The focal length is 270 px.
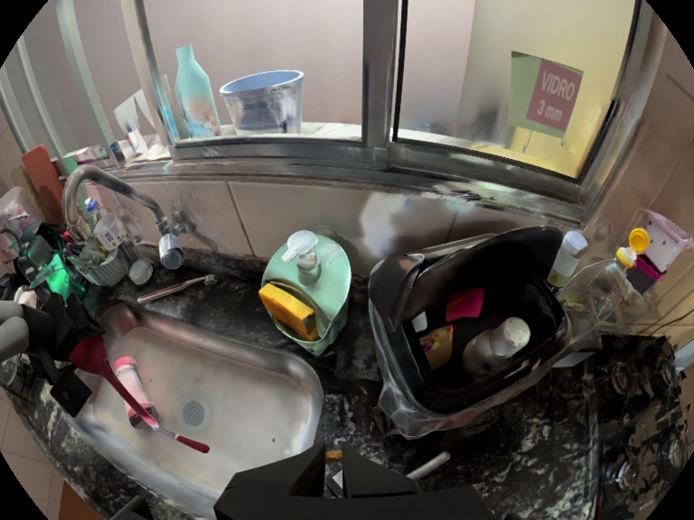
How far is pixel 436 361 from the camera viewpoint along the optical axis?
272mm

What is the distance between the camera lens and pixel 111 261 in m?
0.453

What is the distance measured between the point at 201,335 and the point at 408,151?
48.0 centimetres

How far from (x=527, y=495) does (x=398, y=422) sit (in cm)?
28.7

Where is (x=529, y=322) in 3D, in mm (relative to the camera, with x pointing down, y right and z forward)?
(74, 214, 266)

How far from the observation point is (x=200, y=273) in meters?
0.509

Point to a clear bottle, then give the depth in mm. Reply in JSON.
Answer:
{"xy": [590, 310], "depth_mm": 221}

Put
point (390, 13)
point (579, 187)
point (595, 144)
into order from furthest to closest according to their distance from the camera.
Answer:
1. point (579, 187)
2. point (595, 144)
3. point (390, 13)

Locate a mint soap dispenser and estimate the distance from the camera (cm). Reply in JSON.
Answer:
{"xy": [302, 267], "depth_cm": 31.0}

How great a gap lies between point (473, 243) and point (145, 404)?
65.6cm

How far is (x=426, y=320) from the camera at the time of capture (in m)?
0.310

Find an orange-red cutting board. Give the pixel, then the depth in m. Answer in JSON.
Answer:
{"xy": [51, 190], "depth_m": 0.408}

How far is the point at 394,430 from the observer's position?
312 mm

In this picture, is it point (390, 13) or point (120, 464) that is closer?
point (390, 13)

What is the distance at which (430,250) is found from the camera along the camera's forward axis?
0.282 metres

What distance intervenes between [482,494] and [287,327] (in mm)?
390

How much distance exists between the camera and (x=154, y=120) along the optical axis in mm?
280

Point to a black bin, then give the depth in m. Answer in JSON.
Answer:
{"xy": [450, 403], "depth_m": 0.178}

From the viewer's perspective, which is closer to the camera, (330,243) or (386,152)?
(386,152)

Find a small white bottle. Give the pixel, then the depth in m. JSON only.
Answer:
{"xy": [488, 349], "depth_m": 0.232}

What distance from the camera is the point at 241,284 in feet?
1.632

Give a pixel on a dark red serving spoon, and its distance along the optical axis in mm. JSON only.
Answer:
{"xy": [82, 354], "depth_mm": 249}

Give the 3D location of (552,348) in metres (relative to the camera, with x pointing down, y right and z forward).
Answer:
(0.084, 0.195, 0.198)
